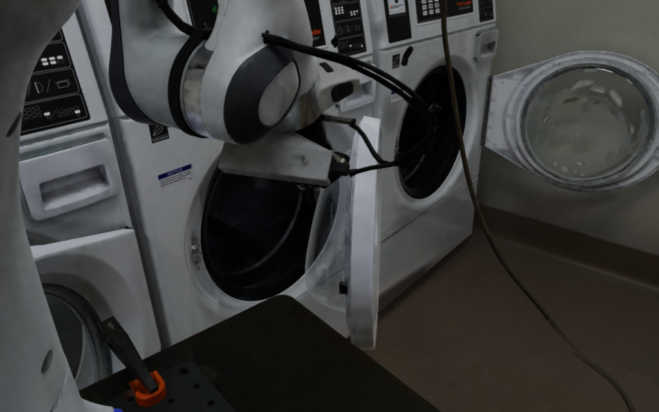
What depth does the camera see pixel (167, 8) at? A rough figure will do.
about 0.5 metres
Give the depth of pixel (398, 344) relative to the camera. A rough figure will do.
about 1.6 metres
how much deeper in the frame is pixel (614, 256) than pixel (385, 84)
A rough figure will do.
about 1.4 metres
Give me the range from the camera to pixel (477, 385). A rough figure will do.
about 1.4 metres
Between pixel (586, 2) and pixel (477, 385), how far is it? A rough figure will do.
about 1.3 metres
